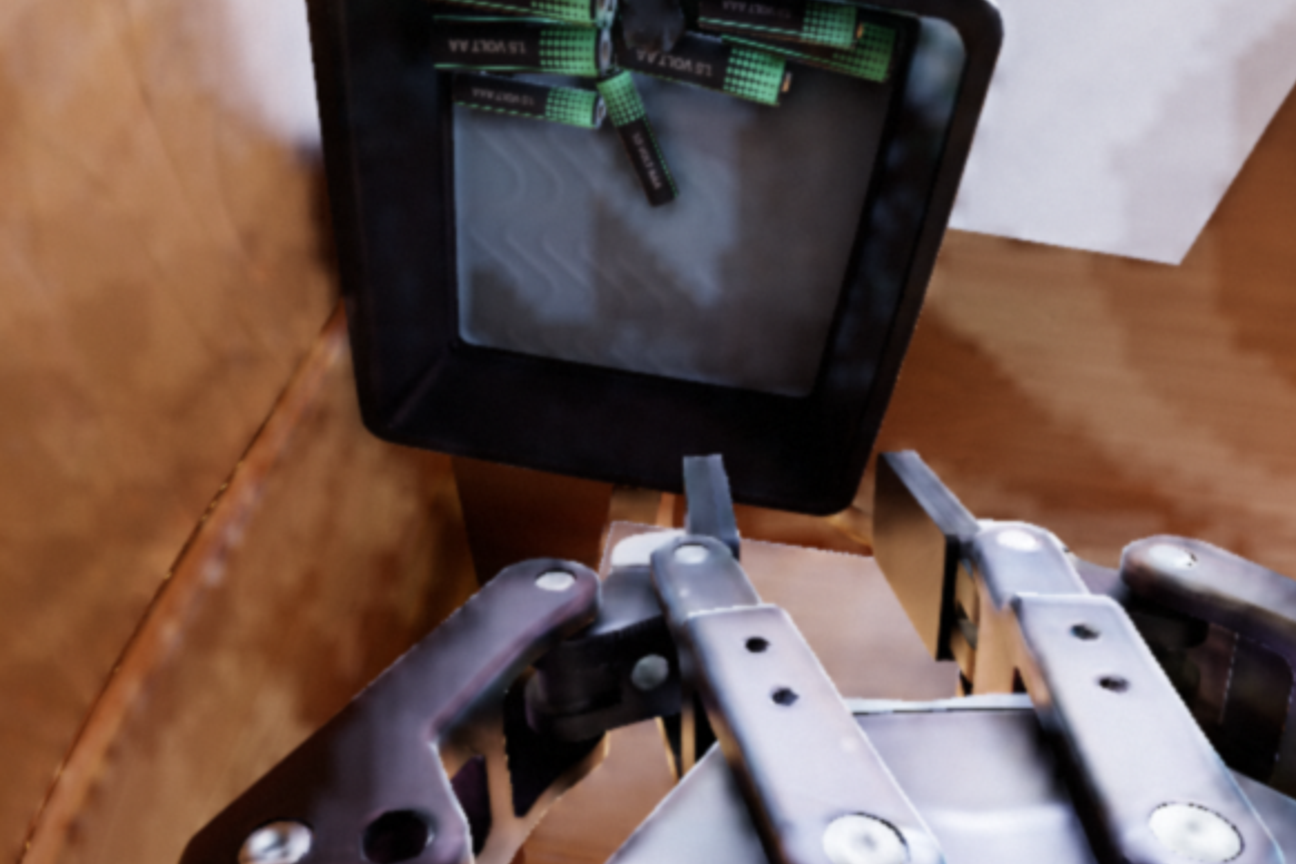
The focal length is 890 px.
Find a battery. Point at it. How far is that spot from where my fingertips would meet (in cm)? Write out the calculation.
Where the fingertips would meet: at (797, 502), depth ≈ 16.8 cm
Battery: at (655, 168), depth ≈ 28.1 cm
Forward = object depth - fingertip depth = 28.1 - 16.8 = 11.3 cm
Right of the fingertips ≈ -2.9 cm
Down from the fingertips ≈ -9.6 cm
Straight-line distance = sqrt(forward^2 + right^2 + down^2) = sqrt(11.3^2 + (-2.9)^2 + (-9.6)^2) = 15.1 cm
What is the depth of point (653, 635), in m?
0.116
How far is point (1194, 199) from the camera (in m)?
0.283
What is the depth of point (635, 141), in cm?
27.6
